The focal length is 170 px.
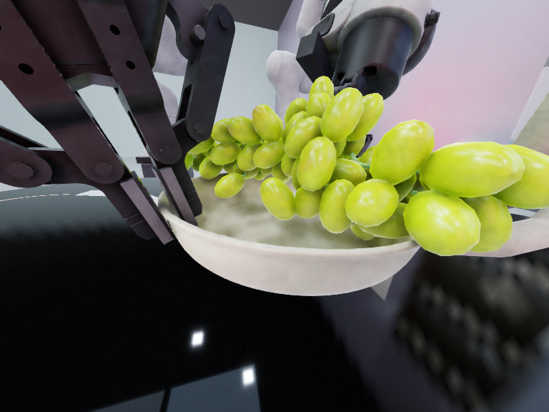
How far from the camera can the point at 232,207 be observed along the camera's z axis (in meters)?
0.19

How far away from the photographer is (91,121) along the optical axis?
61 mm

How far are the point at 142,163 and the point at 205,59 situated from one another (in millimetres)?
681

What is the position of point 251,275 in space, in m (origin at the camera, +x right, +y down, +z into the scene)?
(-0.010, 0.029, 0.071)

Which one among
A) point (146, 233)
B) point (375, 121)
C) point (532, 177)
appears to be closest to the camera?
point (532, 177)

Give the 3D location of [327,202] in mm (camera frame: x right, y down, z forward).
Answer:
(28, -2, 90)

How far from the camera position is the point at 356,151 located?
12.4cm

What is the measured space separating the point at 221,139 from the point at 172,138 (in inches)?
3.17

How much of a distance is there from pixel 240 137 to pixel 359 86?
0.14 metres

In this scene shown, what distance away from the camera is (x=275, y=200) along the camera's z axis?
103mm

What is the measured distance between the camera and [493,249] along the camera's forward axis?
0.07m

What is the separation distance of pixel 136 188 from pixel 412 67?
0.42m

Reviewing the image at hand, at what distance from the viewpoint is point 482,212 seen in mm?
67

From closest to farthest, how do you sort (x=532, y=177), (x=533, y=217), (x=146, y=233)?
(x=532, y=177), (x=146, y=233), (x=533, y=217)

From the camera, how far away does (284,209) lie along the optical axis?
0.347 ft

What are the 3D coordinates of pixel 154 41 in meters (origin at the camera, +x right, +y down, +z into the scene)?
(-0.047, -0.065, 0.068)

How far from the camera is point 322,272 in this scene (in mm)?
66

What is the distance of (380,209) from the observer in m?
0.07

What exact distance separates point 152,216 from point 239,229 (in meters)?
0.07

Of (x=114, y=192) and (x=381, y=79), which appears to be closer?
(x=114, y=192)

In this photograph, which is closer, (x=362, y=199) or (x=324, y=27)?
(x=362, y=199)

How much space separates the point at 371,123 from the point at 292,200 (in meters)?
0.07

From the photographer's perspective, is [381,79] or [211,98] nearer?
[211,98]
